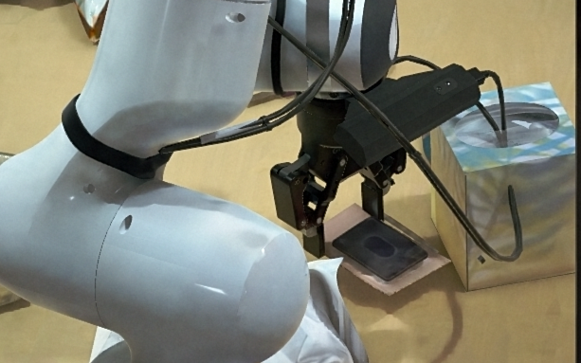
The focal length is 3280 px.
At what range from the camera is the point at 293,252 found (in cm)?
222.9

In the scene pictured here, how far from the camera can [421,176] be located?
3033 millimetres

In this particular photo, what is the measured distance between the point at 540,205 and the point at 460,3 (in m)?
0.461

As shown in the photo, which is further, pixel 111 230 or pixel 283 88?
pixel 283 88

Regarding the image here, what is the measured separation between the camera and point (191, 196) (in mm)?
2251

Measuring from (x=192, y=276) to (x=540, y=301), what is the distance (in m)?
0.727

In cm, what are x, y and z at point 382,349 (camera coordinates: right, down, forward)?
(7.9, 14.5, 283.1)

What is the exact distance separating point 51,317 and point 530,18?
635mm

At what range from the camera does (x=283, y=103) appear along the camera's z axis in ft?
10.303

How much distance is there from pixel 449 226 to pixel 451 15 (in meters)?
0.398

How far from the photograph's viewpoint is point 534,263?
9.478 feet

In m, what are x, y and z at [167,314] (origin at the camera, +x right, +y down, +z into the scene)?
(-0.083, 0.090, 2.219)

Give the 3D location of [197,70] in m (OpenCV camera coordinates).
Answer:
(-0.063, -0.075, 2.212)

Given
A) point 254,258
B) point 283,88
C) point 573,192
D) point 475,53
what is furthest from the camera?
point 475,53

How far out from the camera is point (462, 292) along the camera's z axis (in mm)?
2890

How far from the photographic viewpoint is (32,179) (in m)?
2.267

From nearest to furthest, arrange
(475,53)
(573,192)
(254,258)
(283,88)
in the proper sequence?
(254,258) < (283,88) < (573,192) < (475,53)

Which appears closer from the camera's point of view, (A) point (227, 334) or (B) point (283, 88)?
(A) point (227, 334)

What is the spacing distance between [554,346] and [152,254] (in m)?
0.689

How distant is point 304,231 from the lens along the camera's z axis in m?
2.860

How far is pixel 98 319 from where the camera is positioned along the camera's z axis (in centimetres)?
226.6

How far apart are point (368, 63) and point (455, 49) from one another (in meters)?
0.571

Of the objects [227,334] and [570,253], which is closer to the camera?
[227,334]
